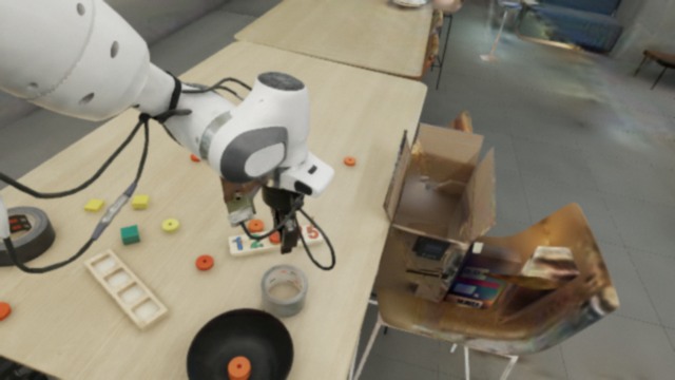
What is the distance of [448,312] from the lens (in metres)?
1.14

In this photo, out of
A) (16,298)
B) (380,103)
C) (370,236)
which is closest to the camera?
(16,298)

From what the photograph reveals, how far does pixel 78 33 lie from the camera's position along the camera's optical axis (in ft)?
1.02

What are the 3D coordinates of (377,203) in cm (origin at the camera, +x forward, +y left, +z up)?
(108.0, -10.7, -3.6)

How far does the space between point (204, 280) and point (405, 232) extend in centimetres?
50.4

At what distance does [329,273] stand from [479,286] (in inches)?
18.89

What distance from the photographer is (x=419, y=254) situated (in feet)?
3.49

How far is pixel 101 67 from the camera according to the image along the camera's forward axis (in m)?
0.33

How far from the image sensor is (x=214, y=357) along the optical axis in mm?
700

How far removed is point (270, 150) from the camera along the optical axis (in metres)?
0.55

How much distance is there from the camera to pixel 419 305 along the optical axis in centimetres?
114.6

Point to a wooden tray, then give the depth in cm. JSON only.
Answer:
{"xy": [129, 301], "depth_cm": 76.8}

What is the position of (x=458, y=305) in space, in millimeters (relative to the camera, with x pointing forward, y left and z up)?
(1171, -355, -340)

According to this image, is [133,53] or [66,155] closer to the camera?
[133,53]

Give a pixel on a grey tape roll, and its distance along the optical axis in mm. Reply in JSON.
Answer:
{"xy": [274, 307], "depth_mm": 761}

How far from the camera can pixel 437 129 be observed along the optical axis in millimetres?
1223

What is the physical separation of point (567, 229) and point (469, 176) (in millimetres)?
317

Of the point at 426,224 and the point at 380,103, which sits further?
the point at 380,103

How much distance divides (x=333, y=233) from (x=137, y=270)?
436mm
